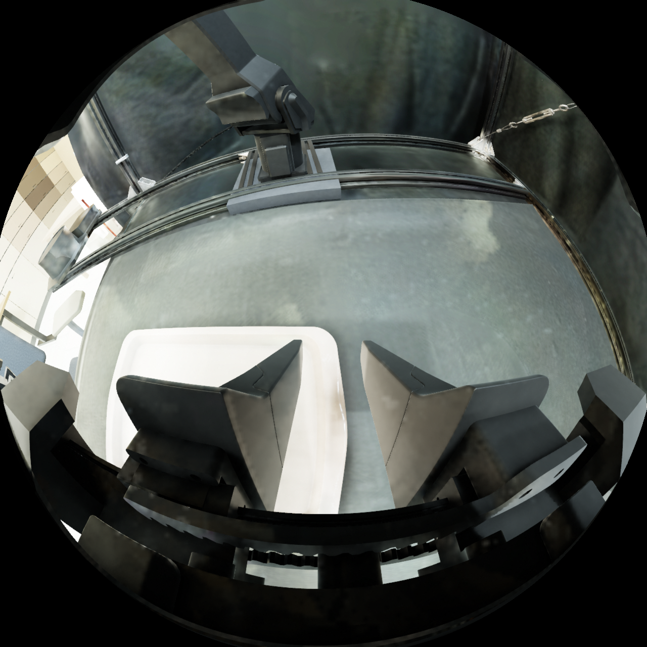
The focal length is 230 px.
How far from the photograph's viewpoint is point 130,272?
234 mm

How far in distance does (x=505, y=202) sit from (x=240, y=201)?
0.383 m

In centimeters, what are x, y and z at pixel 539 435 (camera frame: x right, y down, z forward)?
(4.5, 2.3, 2.9)

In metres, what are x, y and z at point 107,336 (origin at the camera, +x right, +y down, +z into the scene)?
(-0.262, 0.016, 0.192)

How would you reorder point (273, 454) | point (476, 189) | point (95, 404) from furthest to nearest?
point (476, 189), point (95, 404), point (273, 454)

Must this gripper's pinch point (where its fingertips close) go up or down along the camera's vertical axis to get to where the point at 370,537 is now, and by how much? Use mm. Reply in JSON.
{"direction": "down", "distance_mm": 16}

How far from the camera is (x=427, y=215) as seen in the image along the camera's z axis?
232mm

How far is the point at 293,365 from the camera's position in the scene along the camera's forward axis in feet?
0.271

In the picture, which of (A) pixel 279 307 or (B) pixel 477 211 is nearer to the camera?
(A) pixel 279 307

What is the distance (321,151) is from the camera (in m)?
0.290

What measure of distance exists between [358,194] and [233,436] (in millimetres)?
292

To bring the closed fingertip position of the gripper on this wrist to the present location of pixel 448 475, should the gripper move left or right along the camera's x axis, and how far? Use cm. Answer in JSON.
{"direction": "right", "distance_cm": 2.6}

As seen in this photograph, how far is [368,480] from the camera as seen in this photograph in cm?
12.8

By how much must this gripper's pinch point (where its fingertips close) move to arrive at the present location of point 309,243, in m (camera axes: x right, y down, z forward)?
(-0.018, -0.092, 0.110)

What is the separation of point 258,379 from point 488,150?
585 millimetres

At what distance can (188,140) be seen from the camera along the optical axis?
31.3cm

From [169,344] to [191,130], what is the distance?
44.9 centimetres

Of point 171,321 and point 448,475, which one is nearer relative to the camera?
point 448,475

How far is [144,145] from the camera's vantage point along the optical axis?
0.864 feet

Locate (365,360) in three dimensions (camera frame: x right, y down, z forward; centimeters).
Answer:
(1.8, 1.6, 9.8)

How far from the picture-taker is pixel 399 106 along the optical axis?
282 millimetres

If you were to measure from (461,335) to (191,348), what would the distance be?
22.9 cm

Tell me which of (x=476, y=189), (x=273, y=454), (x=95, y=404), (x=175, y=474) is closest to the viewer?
(x=175, y=474)

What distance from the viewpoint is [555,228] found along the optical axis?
0.219 metres

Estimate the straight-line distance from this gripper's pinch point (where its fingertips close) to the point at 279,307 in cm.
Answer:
9.5

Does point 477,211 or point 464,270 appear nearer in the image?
point 464,270

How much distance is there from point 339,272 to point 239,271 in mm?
97
